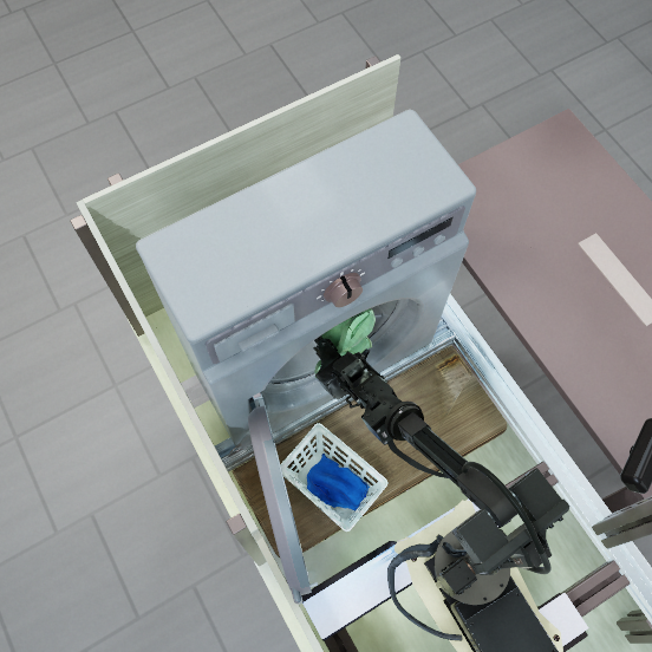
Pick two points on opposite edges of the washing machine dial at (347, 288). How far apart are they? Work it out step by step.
Real span ≈ 4.8 cm
Endpoints: (327, 302), (361, 279)
Apparent span = sqrt((361 - 327)^2 + (302 - 279)^2) = 41 px
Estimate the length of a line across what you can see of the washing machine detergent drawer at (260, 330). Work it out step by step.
Real span ≈ 9.9 cm
Endpoints: (217, 354), (293, 313)
Apparent span = sqrt((293 - 217)^2 + (354 - 313)^2) = 86 px
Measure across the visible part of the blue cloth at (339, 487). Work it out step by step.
Real span ≈ 9.6 cm
Endpoints: (310, 470), (361, 500)
Apparent span = sqrt((361 - 310)^2 + (500 - 470)^2) = 59 px
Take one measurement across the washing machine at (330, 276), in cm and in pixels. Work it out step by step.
Real span ≈ 37.7 cm
Endpoints: (183, 349), (469, 209)
Apparent span = sqrt((469 - 183)^2 + (349 - 209)^2) = 318 px
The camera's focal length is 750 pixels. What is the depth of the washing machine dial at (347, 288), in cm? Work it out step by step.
Distance = focal length * real span / apparent span = 750 * 4.8 / 41 = 87.8 cm
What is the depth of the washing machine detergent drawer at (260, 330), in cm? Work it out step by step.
Distance = focal length * real span / apparent span = 750 * 9.9 / 86 = 86.3 cm
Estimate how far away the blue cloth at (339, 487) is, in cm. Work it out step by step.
Distance = focal length * real span / apparent span = 750 * 9.6 / 59 = 122.0 cm
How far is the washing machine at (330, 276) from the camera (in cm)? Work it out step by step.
Distance = focal length * real span / apparent span = 750 * 37.7 / 318 = 88.9 cm
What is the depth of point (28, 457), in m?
2.089
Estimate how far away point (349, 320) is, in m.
1.080
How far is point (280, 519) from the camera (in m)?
0.863
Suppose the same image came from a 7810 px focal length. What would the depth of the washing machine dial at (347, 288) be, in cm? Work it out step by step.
Distance = focal length * real span / apparent span = 7810 * 4.8 / 41 = 914.3 cm
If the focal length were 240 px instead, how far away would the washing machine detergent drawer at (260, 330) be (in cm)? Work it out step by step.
Distance = focal length * real span / apparent span = 240 * 9.9 / 86 = 27.6 cm
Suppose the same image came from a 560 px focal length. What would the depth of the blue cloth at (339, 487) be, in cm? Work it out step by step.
Distance = focal length * real span / apparent span = 560 * 9.6 / 59 = 91.1 cm
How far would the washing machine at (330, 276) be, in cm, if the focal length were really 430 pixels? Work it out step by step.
Distance = focal length * real span / apparent span = 430 * 37.7 / 318 = 51.0 cm
